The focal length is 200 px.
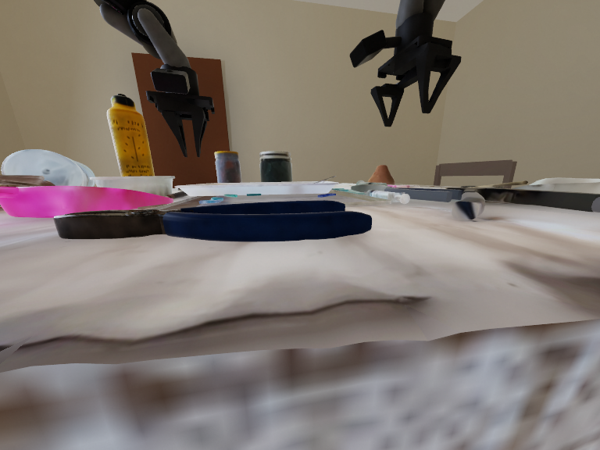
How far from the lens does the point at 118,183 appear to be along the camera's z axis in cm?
30.7

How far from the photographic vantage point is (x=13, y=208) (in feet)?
0.619

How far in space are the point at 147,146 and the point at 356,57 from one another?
0.470m

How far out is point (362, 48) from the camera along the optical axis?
30.5 cm

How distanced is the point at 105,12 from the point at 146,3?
2.42 inches

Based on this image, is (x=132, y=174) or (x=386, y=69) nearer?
(x=386, y=69)

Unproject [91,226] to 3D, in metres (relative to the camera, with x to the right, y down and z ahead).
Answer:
(-0.120, 0.001, 0.114)

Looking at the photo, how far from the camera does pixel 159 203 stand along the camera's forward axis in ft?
0.861

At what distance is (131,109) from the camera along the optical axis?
423 mm

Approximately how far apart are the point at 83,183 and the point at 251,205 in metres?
0.497

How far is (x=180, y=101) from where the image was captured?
34.5 centimetres

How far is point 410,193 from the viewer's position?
0.257 m

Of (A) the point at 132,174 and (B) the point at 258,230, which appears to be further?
(A) the point at 132,174

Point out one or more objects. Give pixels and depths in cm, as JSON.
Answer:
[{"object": "yellow bottle", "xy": [133, 162], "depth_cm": 43.3}, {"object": "blue handled nippers", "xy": [242, 218], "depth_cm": 10.4}, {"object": "white tray", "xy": [221, 187], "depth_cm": 31.7}]

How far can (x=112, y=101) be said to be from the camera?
413 millimetres

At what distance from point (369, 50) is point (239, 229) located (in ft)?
1.197

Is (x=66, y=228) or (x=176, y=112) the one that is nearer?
(x=66, y=228)

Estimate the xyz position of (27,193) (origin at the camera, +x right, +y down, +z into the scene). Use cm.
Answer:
(-24.6, -2.9, 17.9)
